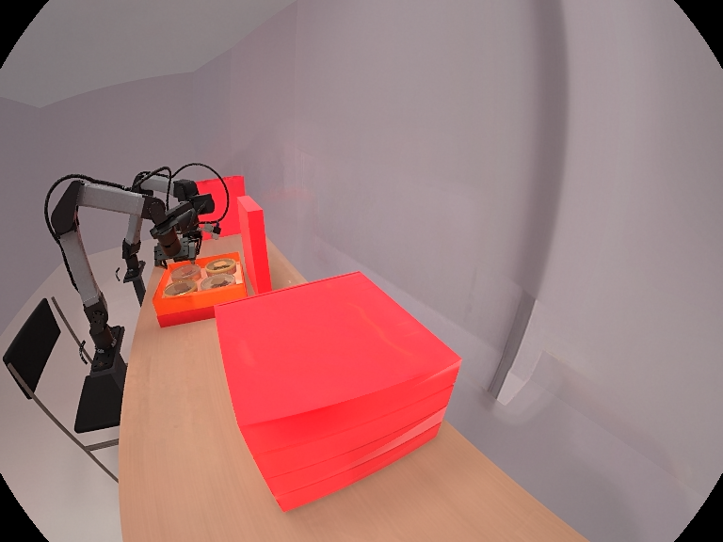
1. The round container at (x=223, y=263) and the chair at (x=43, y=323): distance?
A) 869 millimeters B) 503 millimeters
A)
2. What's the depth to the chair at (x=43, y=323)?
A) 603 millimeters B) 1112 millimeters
A)
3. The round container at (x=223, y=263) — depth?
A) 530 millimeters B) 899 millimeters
B)
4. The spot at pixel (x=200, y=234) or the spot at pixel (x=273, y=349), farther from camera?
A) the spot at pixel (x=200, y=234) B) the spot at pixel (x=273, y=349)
A)
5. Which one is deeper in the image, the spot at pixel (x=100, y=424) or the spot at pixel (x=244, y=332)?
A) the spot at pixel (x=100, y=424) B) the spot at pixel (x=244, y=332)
A)
